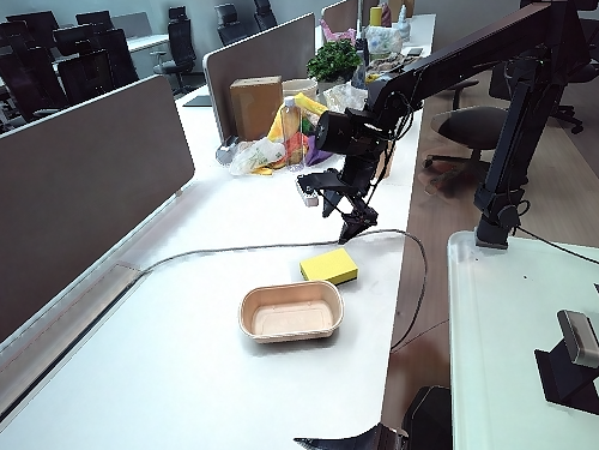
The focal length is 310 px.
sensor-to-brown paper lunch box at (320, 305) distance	0.607 meters
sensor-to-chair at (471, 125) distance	1.918 meters
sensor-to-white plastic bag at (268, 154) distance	1.026 meters
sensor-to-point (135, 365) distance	0.533 meters
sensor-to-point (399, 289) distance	1.551 meters
